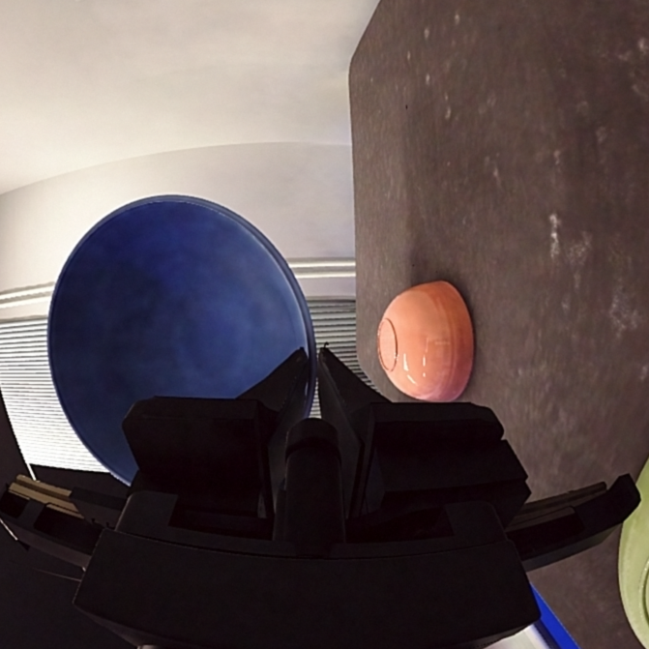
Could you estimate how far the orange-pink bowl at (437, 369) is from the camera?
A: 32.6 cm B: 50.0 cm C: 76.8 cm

A: 32.6 cm

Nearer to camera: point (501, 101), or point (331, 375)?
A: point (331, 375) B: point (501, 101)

A: point (331, 375)

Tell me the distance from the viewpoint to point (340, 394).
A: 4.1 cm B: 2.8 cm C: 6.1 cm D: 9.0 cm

D: 9.0 cm

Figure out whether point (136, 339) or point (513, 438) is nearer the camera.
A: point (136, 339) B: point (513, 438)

A: point (136, 339)

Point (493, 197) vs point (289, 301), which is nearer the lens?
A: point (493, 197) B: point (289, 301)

B: point (289, 301)

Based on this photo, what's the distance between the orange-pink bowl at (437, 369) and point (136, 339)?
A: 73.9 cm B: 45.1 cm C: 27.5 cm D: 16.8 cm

C: 27.5 cm

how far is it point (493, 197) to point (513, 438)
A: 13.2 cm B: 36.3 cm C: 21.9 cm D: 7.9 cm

C: 21.9 cm

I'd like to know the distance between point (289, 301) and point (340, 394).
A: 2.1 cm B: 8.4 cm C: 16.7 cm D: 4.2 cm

B: 8.4 cm

